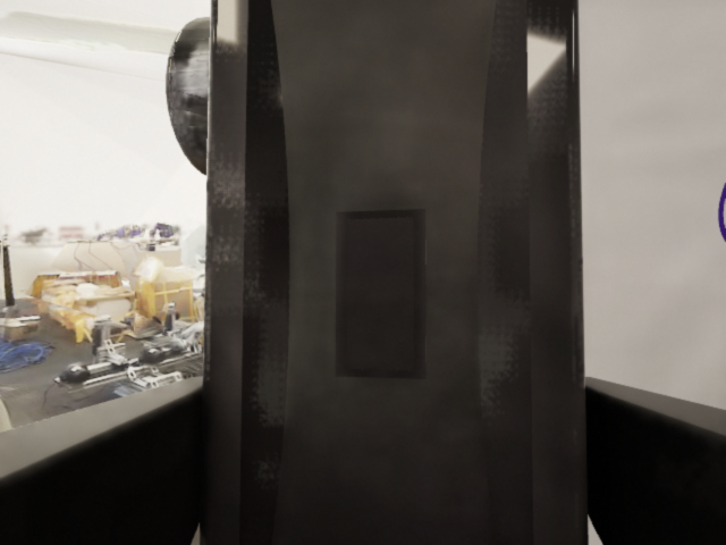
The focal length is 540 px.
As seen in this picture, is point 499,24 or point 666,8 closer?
point 499,24

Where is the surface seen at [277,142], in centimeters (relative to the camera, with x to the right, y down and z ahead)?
(-1.1, -1.7, 7.1)

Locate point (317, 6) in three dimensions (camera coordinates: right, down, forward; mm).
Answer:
(-6, -35, 71)

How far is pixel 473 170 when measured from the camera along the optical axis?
0.07 m

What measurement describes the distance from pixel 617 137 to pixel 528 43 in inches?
4.92

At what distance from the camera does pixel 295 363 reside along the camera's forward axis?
0.07 metres

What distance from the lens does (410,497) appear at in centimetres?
6.5

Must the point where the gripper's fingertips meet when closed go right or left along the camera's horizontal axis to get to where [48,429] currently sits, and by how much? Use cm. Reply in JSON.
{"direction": "left", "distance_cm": 3.2}

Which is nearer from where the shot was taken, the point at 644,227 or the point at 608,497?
the point at 608,497

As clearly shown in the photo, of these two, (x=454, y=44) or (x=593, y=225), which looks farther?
(x=593, y=225)

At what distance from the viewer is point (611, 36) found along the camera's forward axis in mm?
168

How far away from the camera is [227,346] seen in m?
0.07

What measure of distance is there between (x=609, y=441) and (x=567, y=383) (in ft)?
0.04

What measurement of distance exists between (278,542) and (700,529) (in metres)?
0.05

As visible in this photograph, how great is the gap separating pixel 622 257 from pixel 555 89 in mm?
131

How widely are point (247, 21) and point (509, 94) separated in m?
0.04

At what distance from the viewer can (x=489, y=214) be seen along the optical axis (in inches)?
2.55

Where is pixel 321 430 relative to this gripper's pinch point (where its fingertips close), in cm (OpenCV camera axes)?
(-0.7, -0.2, -1.5)

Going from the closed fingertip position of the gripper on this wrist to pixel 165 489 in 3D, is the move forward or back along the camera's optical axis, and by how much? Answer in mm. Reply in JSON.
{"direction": "back", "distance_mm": 22}

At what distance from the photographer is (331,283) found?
6.9 cm

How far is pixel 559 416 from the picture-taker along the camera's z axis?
0.201 feet

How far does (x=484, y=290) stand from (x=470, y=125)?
0.02 metres

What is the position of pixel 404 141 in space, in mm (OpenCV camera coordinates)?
(5, -16, 68)

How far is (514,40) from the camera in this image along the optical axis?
0.07 m

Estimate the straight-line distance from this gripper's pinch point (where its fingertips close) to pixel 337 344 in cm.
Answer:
2.0
